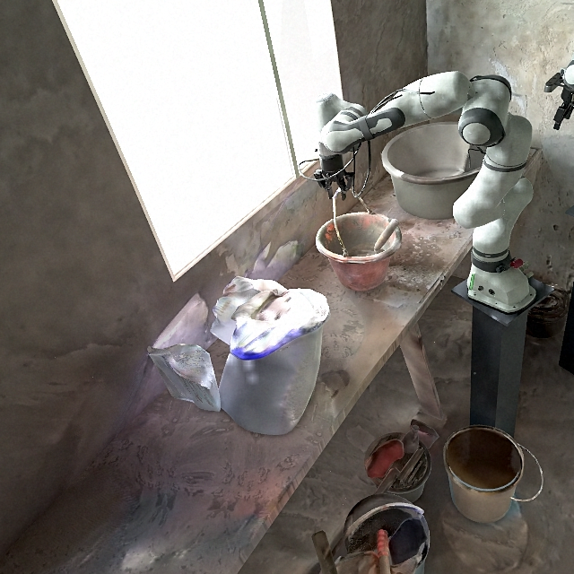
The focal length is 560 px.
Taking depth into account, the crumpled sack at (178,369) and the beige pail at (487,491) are 1.21 m apart.
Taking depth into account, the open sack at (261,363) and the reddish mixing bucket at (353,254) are 0.69 m apart.
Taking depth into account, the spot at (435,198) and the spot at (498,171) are 0.64 m apart.
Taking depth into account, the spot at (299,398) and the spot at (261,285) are 0.41 m apart.
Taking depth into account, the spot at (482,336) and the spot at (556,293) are 1.08 m apart.
